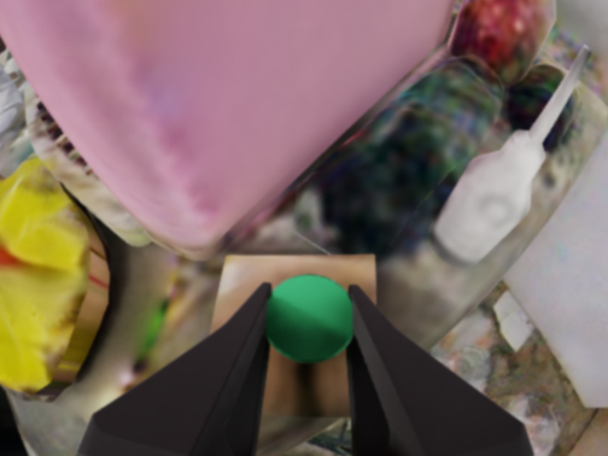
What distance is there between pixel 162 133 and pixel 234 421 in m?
0.084

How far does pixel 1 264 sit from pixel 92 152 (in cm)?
9.2

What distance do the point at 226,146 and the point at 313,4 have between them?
5.7cm

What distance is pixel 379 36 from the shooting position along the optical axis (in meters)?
0.139

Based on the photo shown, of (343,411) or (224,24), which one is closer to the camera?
(224,24)

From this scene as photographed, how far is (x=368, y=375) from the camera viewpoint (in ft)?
0.299

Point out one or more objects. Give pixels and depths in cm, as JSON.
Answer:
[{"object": "yellow bag", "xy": [63, 278], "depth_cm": 11.4}, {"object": "dark red glass jar", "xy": [496, 15], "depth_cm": 16.4}, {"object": "green cylinder", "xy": [303, 323], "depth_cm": 9.5}, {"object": "small glue bottle", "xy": [472, 233], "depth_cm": 12.0}]

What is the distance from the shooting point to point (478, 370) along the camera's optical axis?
724mm

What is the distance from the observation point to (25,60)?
0.159 feet

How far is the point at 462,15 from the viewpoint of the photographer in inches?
7.65

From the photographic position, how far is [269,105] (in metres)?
0.108

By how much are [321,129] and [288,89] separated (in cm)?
4.6

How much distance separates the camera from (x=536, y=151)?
8.6 cm

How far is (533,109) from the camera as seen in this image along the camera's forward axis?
0.182 m

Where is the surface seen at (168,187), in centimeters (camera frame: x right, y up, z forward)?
(-4.2, 1.2, 9.4)

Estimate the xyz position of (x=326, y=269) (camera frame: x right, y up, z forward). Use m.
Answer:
(0.009, -0.017, 0.129)

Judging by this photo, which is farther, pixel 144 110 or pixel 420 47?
pixel 420 47

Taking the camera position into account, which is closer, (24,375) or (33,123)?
(24,375)
